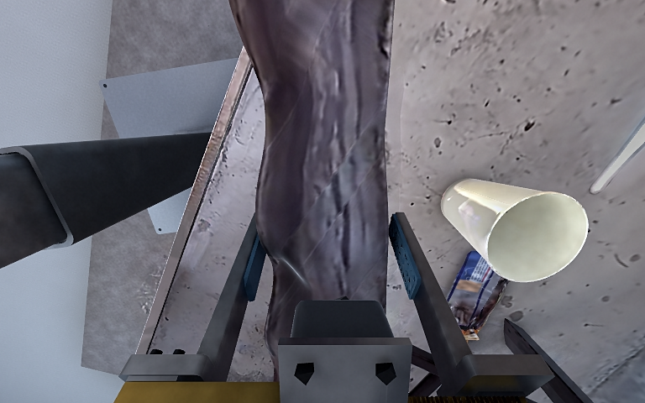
**How far ahead, along the approach direction, is the cream plastic cup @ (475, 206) from the gripper fingers? Answer in a sentence.**
Counting only the direction the gripper points, the cream plastic cup is ahead of the jaw tips by 5.9 cm.

**Is the cream plastic cup to your left, gripper-wise?**
no

